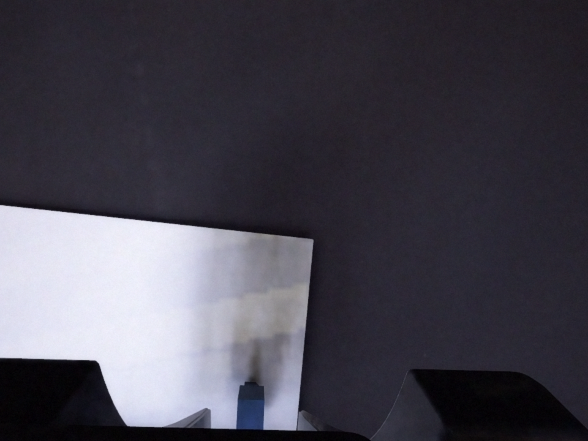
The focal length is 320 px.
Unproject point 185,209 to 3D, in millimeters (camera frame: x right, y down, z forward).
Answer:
(-64, -7, 181)

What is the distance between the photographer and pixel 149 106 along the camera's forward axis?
185 mm

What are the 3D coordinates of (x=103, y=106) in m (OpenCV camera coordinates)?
(-0.114, -0.068, 0.182)

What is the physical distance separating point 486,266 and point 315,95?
0.464 ft

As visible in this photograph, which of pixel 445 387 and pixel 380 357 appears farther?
pixel 380 357

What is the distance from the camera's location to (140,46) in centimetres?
18.9

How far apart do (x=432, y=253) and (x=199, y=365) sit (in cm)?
14.4

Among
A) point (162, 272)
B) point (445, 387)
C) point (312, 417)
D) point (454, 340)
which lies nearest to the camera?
point (445, 387)

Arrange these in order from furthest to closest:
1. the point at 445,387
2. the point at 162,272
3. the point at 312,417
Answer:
the point at 162,272 > the point at 312,417 > the point at 445,387

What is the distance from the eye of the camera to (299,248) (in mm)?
179

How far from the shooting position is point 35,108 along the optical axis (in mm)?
178

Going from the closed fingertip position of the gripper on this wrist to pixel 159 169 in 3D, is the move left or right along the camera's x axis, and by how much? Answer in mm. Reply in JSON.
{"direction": "left", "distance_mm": 61}

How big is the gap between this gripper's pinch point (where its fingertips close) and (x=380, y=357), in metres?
0.078

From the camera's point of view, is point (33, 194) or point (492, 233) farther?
point (492, 233)

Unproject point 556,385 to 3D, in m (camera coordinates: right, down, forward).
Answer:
(0.144, 0.092, 0.192)

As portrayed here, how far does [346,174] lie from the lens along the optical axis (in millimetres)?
193

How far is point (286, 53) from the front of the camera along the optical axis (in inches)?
7.81

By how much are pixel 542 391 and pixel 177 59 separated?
216 millimetres

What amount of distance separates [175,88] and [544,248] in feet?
0.779

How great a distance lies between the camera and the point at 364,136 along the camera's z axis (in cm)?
19.7

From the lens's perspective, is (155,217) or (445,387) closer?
(445,387)

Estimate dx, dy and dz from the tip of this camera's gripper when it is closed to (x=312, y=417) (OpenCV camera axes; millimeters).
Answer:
(25, -12, -17)

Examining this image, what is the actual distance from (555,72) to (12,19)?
338 mm

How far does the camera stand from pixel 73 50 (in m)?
0.184

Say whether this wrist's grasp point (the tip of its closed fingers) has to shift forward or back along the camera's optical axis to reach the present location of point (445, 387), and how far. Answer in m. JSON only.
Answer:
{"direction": "back", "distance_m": 0.094}

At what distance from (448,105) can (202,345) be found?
202 mm

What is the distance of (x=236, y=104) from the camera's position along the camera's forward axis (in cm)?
19.1
